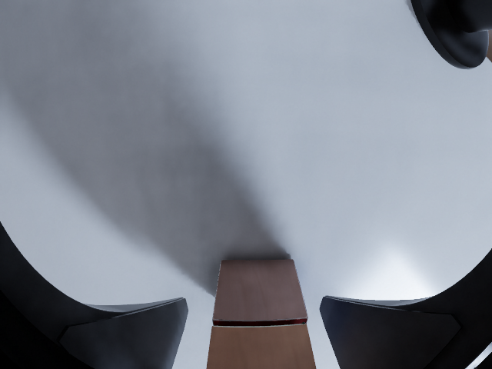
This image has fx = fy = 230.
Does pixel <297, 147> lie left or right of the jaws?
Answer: Looks like right.
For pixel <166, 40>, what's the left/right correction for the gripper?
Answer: 40 millimeters left, more or less.
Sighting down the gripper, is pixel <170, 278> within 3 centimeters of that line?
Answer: No
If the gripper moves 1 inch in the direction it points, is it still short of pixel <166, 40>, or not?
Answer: No
